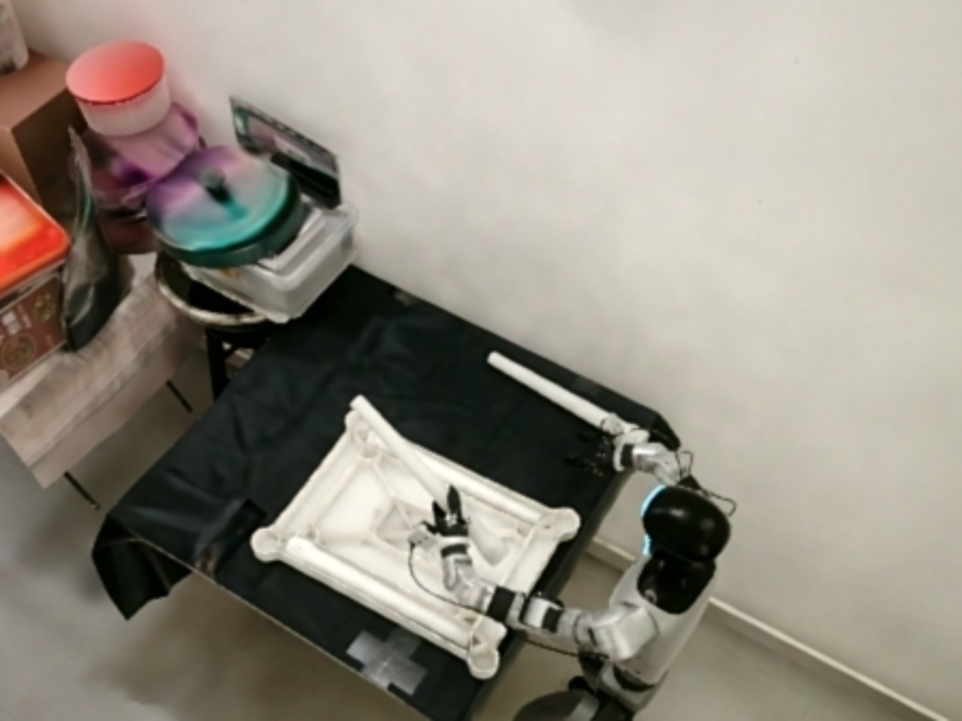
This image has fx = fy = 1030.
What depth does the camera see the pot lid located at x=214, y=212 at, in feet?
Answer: 7.6 feet
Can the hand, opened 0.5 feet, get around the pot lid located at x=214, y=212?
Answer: no
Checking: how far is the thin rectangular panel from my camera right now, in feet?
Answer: 7.8 feet
